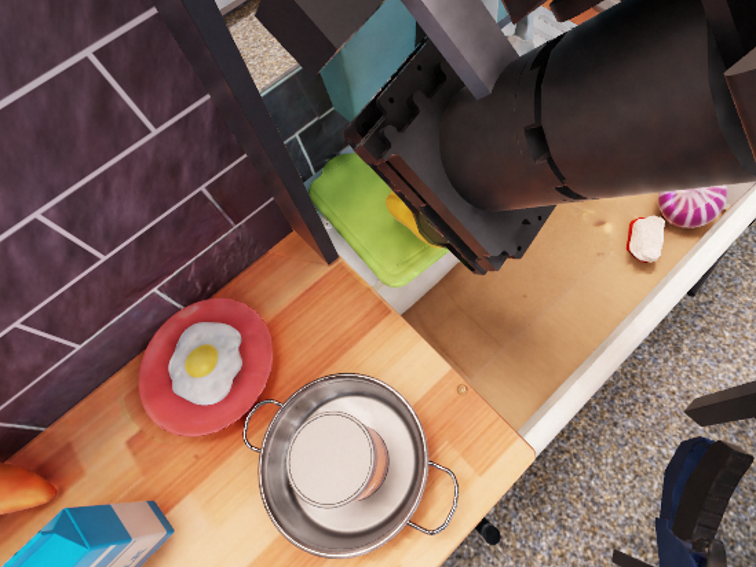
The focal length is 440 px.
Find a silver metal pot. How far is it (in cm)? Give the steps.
Location: (351, 523)
Edges: (324, 375), (377, 548)
Span in pixels = sqrt((377 - 324)^2 + (548 - 375)^2) = 181 px
Real span ≈ 9.8 cm
Distance = focal length * real span / span in pixels = 440 * 9.8 / 181 = 23.8 cm
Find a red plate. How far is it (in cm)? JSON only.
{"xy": [232, 406], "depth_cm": 29.2}
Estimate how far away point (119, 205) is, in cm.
23.4
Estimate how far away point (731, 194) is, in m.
0.416
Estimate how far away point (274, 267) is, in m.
0.343
